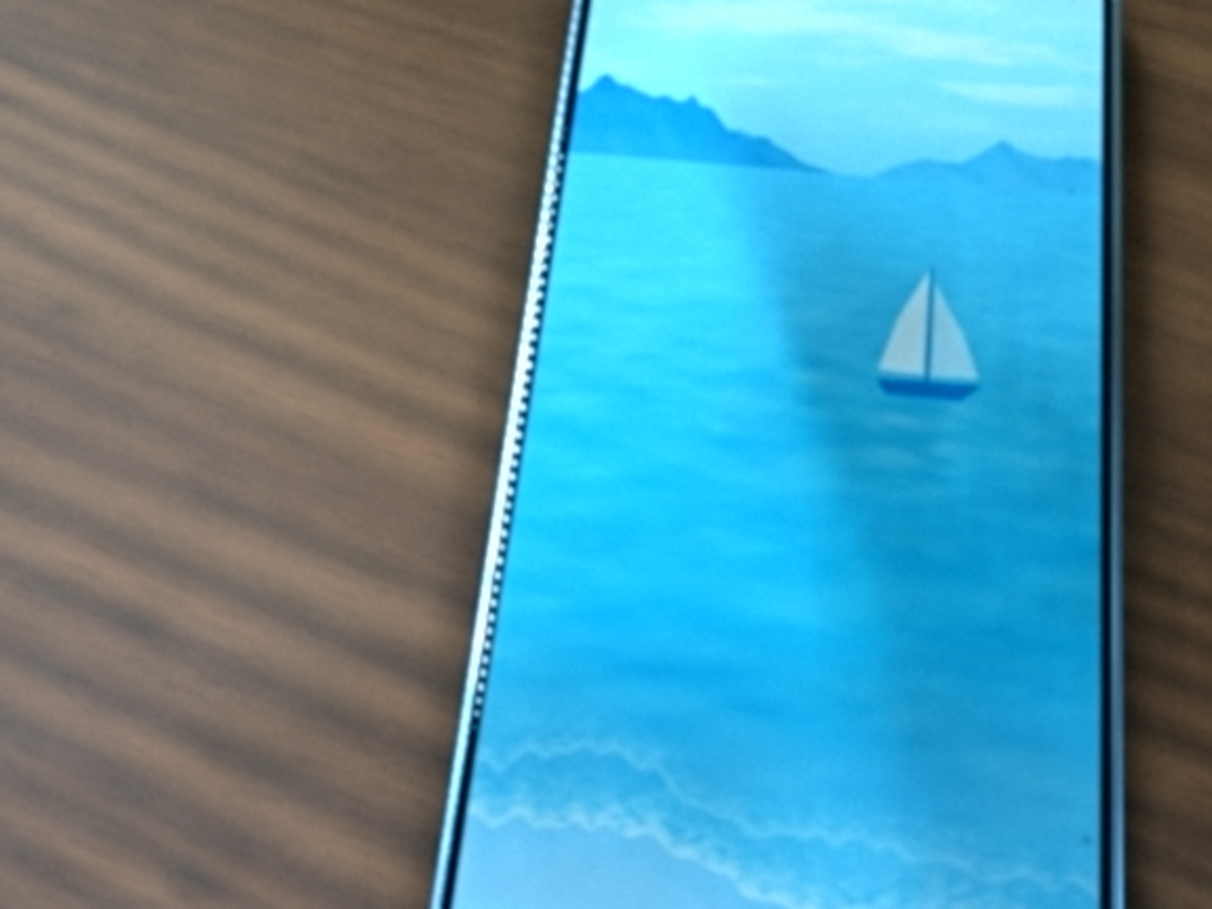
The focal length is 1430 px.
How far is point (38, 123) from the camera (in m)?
0.195
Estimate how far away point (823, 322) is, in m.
0.170
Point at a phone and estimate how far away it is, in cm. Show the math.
Location: (853, 541)
Endpoints: (509, 414), (1120, 414)
Size in pixels = 1120 - 509 = 611 px
Physical size: about 7.1 cm
Distance = focal length * physical size / size in pixels = 1430 * 7.1 / 611 = 16.6 cm
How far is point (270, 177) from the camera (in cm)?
19.1
